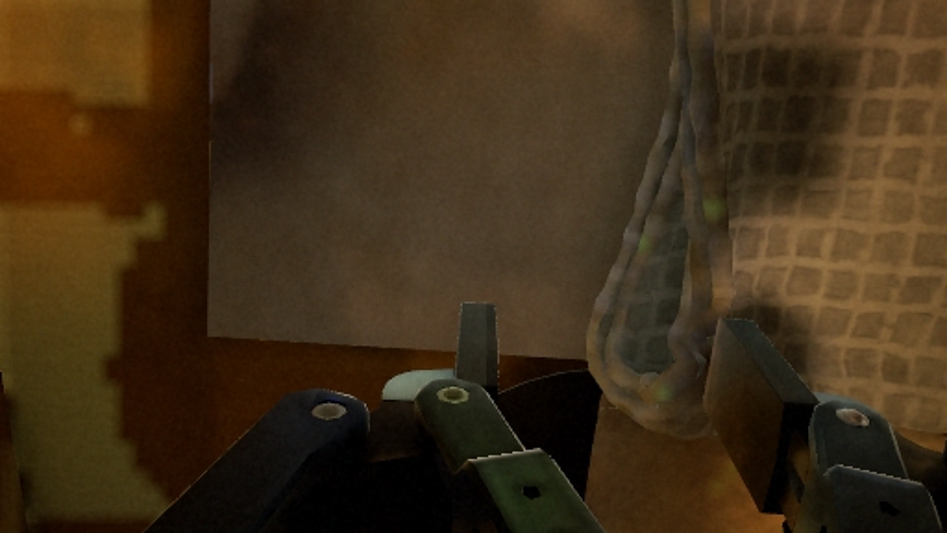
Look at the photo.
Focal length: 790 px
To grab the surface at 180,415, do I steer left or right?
left

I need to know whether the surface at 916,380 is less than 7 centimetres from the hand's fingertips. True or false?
false

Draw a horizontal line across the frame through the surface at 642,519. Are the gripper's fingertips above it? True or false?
true

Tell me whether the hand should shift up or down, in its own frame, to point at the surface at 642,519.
down

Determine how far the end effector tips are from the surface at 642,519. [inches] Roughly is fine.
4 inches

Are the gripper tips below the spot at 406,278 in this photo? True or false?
true

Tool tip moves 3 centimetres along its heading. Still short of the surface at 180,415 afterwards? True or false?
true

